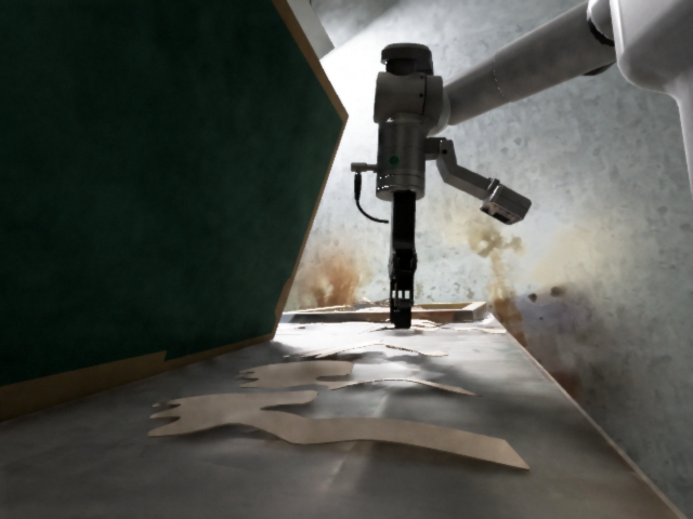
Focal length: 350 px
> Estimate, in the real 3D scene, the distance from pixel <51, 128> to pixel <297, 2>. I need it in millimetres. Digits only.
1600
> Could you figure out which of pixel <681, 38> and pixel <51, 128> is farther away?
pixel <681, 38>
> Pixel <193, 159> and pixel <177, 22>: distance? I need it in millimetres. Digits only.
100
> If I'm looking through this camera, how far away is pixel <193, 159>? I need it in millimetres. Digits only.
304
